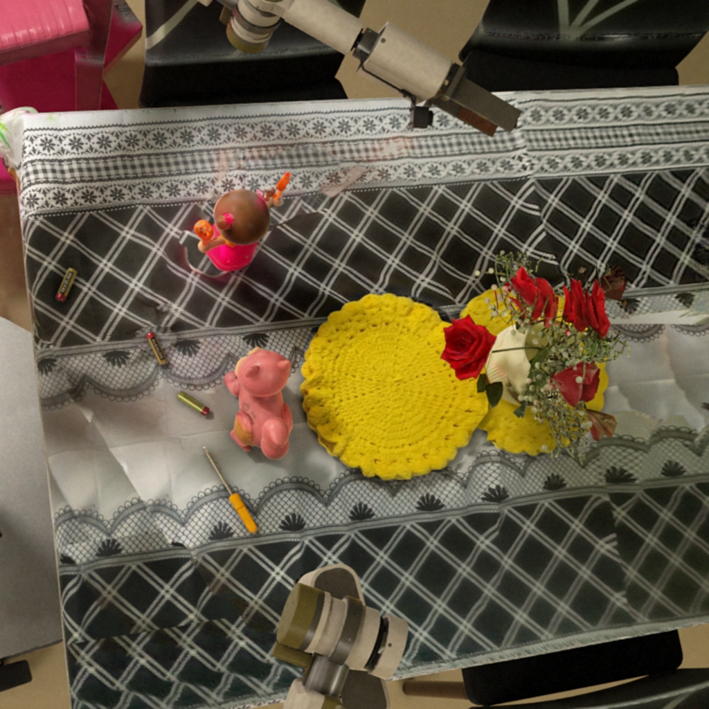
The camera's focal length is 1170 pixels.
Depth-wise, of point (438, 90) and the pink dress doll toy located at (239, 212), the nearer is point (438, 90).
The rose bouquet located at (463, 343) appears at a camera distance of 5.3ft.
The estimated depth of point (512, 110) from the camera is 4.3ft.
From the viewpoint of this photo, the pink animal toy located at (272, 372) is 5.1ft away.
The camera is separated from the yellow crochet mat located at (362, 406) by 5.6ft.
